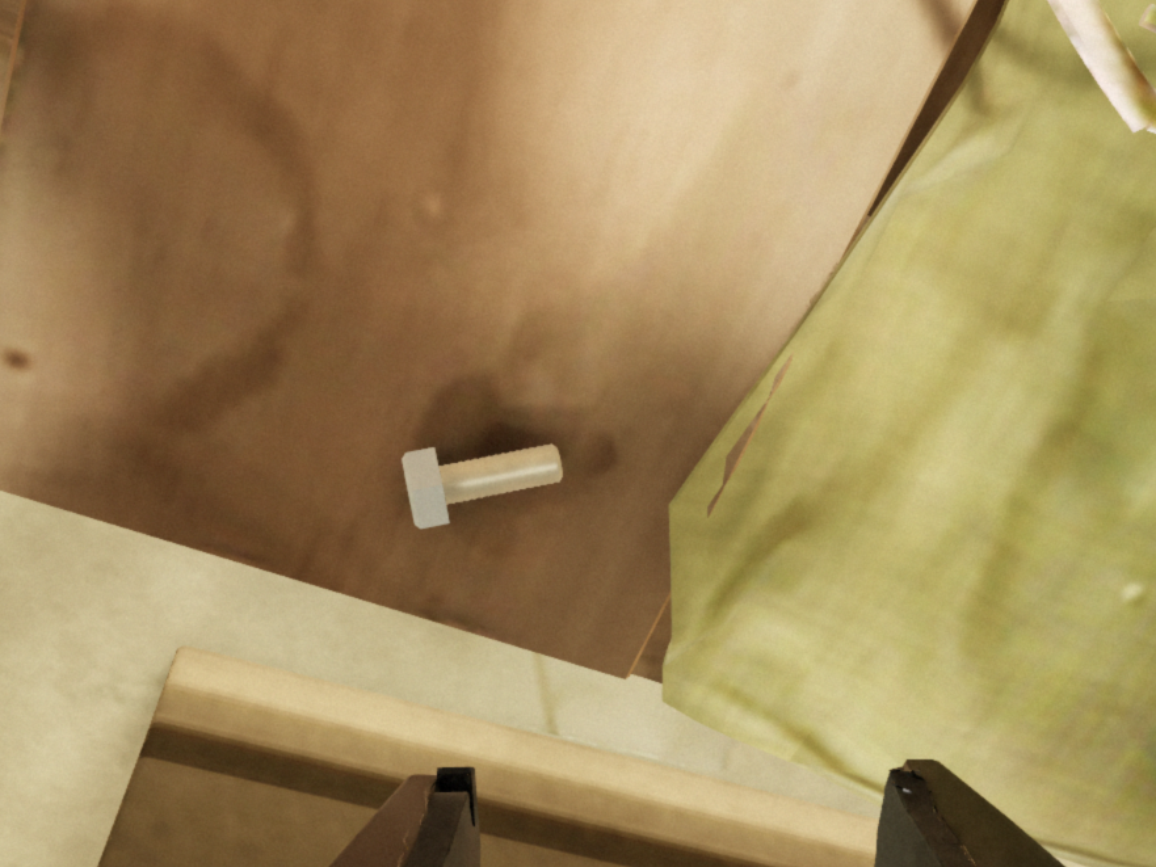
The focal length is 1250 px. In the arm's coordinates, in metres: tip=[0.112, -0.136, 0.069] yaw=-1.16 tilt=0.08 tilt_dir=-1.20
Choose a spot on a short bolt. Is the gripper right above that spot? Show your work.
Short bolt: pixel (427, 480)
Spot straight below the gripper: (609, 434)
Offset right in the picture ≈ -0.023 m
Offset up in the picture ≈ 0.000 m
Picture right, in the arm's axes = (cos(yaw), sin(yaw)) = (cos(-1.16), sin(-1.16)) = (0.399, -0.917)
Picture up, in the arm's axes = (-sin(yaw), cos(yaw)) = (0.917, 0.399)
Move = offset right × picture right + offset up × picture up = -0.023 × (0.399, -0.917) + 0.000 × (0.917, 0.399) = (-0.009, 0.021) m
Goal = tip + move = (0.112, -0.136) + (-0.009, 0.021) = (0.103, -0.115) m
Distance to move = √((-0.009)² + 0.021²) = 0.023 m
Lined up (within 0.02 m)? 0.023 ≥ 0.02, so no
